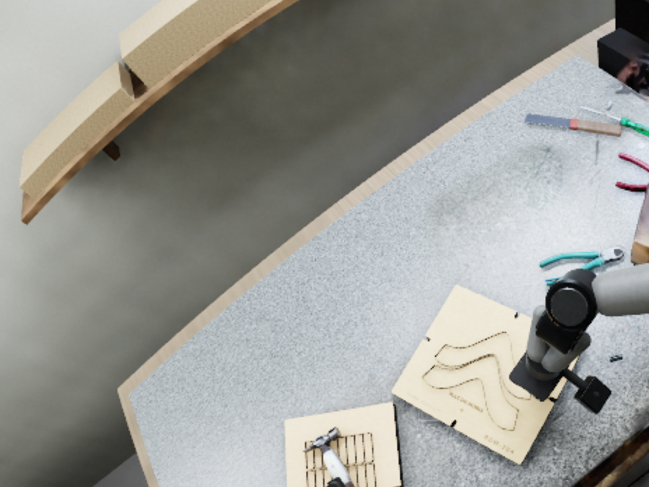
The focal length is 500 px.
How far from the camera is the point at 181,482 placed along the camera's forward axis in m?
0.971

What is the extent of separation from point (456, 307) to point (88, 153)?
84.1cm

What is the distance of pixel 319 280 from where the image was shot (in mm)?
1069

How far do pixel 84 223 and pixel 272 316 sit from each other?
0.709 meters

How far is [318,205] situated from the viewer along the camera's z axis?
1743 mm

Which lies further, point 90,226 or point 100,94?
point 90,226

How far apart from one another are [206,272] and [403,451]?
1107 mm

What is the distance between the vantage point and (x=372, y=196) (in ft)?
3.692

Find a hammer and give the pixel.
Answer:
[332, 466]

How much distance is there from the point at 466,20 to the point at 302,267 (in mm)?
952

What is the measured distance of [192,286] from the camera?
1.743 meters

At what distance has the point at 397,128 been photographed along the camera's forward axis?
1646mm

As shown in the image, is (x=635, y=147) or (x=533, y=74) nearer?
(x=635, y=147)

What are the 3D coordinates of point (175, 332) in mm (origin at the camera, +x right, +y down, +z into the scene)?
(-578, 323, 1858)

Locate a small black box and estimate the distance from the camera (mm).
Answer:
(641, 73), 962 mm

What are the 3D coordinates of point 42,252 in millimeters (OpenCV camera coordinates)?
(-855, -5, 1368)

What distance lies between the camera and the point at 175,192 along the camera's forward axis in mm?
1462

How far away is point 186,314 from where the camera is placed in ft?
5.976

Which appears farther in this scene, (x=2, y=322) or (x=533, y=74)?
(x=2, y=322)
